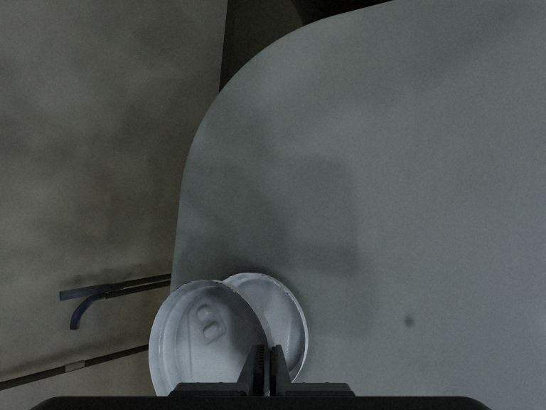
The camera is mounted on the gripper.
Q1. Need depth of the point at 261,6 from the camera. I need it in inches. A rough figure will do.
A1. Approximately 63 inches

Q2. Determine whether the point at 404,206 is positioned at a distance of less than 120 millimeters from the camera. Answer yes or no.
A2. No

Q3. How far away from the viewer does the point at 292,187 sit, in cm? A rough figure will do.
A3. Approximately 25 centimeters

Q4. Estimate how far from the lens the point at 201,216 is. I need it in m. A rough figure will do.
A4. Approximately 0.29 meters

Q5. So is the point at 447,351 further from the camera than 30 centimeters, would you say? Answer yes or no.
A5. No

